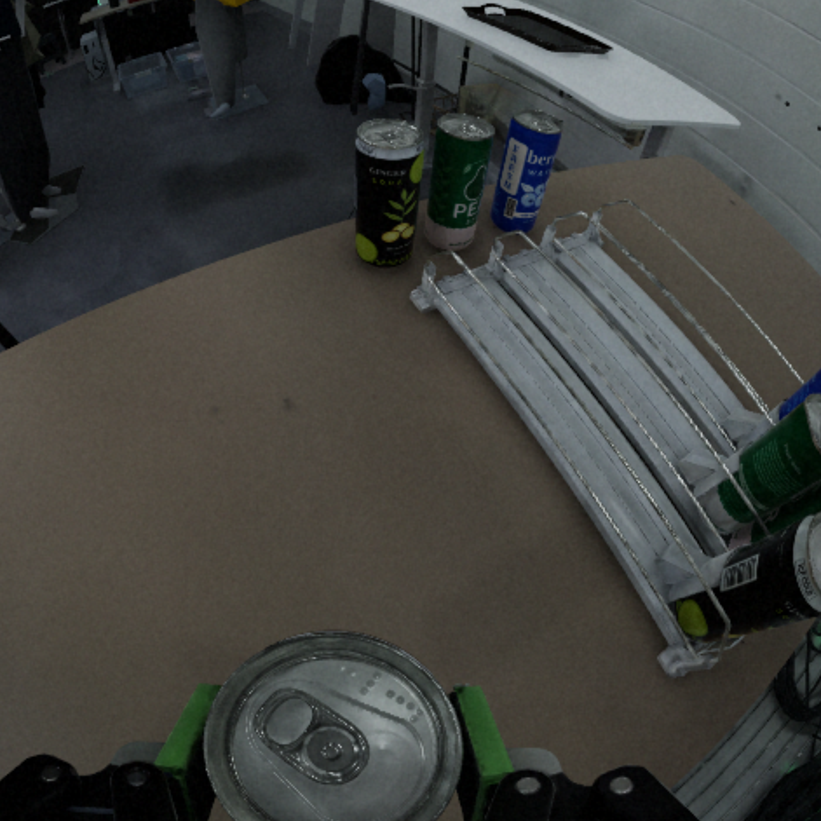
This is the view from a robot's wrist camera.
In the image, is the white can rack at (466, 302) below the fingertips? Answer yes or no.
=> No.
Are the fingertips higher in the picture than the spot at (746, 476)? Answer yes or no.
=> No.
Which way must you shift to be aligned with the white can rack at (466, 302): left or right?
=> Looks like right.
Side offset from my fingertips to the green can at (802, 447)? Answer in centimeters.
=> 27.2 cm to the right.
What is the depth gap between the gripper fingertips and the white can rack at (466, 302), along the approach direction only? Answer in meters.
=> Still 0.291 m.
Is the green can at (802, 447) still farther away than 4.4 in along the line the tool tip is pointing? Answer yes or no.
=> No.
